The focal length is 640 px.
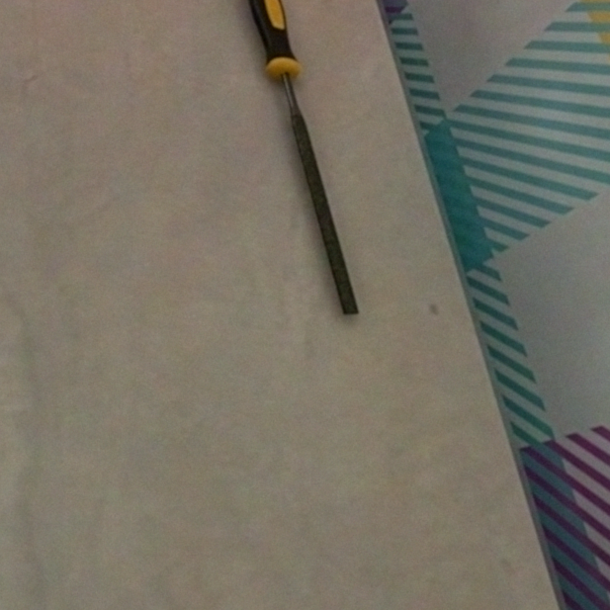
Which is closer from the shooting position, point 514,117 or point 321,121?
point 321,121

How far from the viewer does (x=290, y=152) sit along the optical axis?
0.267m

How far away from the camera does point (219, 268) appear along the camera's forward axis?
0.227 m

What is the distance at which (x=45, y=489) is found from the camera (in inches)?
6.73

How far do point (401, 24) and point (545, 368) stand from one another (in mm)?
227

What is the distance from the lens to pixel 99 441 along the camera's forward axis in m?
0.183

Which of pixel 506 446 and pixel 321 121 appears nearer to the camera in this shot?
pixel 506 446

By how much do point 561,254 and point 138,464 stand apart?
8.10 inches

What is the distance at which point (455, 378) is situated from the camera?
0.863 feet

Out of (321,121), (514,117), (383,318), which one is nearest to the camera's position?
(383,318)

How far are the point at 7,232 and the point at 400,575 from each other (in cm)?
16.4

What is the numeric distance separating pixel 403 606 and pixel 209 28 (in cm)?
23.5

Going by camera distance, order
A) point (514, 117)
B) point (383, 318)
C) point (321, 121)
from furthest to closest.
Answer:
point (514, 117) > point (321, 121) > point (383, 318)

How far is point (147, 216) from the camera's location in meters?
0.220

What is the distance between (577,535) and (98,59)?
27.2 centimetres

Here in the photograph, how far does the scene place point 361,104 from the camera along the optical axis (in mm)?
305

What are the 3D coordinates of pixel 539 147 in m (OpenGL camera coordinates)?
(0.109, 0.075, -0.306)

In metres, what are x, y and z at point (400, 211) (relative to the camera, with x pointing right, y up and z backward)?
(0.042, 0.042, -0.287)

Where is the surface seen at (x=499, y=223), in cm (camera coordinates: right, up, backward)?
(9.5, 4.1, -32.4)

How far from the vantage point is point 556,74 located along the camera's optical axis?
300 millimetres

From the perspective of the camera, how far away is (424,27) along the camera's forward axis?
375 mm

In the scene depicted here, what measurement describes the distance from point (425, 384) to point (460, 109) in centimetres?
17.0
